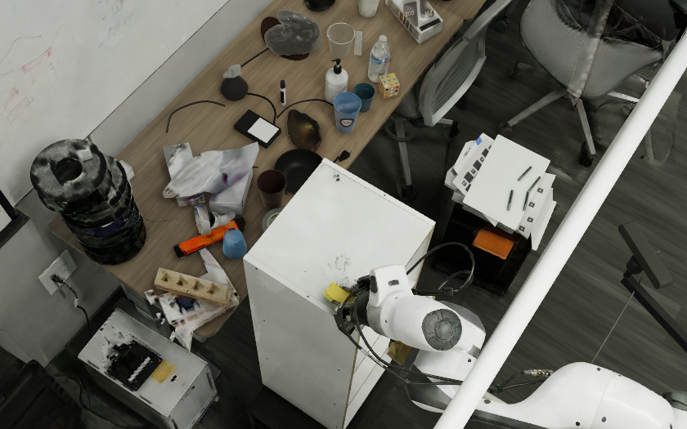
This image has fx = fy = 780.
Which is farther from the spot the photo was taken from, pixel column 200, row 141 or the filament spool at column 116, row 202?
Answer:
pixel column 200, row 141
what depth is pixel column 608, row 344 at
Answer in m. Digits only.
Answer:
3.09
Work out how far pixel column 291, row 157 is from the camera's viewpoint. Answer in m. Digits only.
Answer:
2.55
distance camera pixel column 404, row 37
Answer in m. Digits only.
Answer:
2.86
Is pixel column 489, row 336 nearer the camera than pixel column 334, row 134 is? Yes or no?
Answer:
No
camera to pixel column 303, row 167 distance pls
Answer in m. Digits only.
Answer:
2.56
